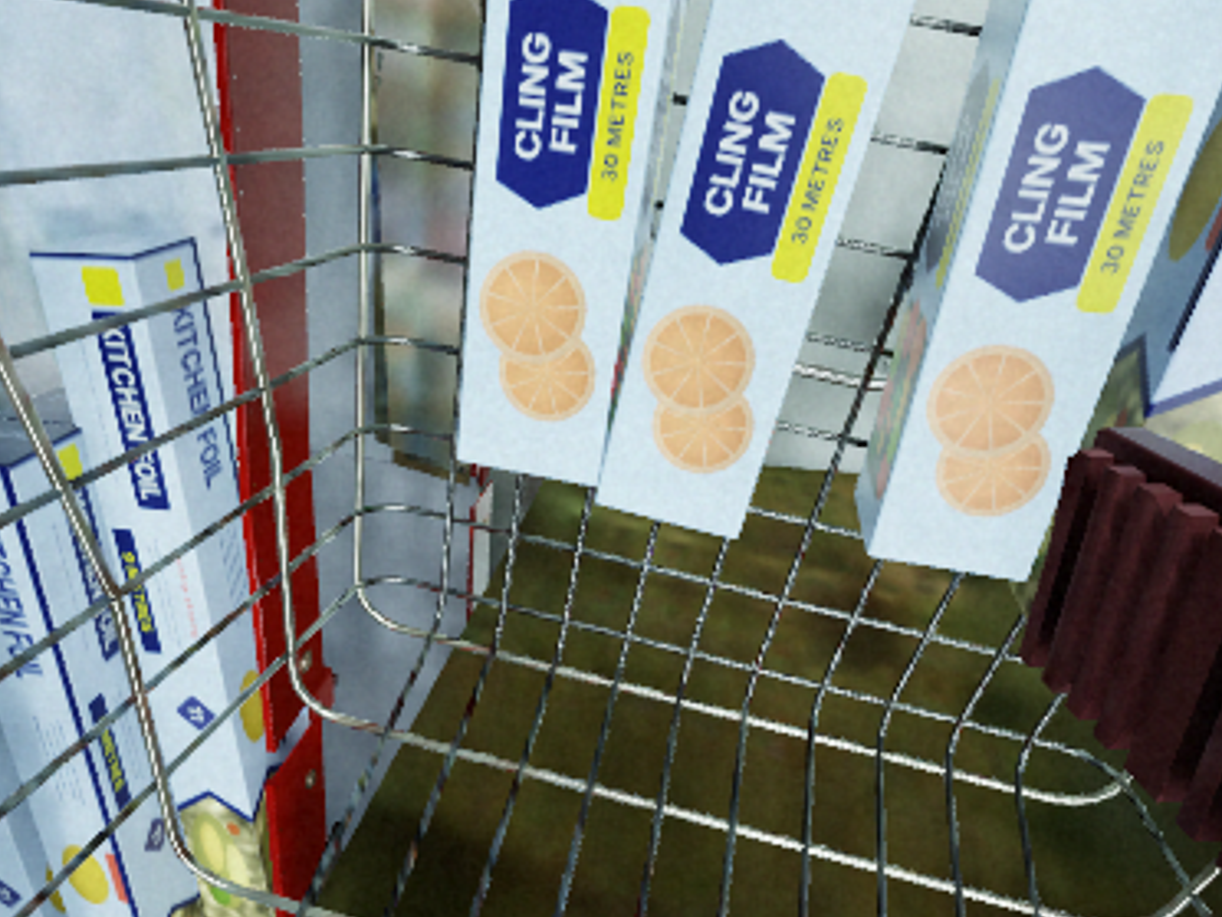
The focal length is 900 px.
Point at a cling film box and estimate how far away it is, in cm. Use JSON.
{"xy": [596, 119], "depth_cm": 21.8}
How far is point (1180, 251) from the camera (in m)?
0.226
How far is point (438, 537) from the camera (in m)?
0.702
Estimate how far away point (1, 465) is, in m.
0.293
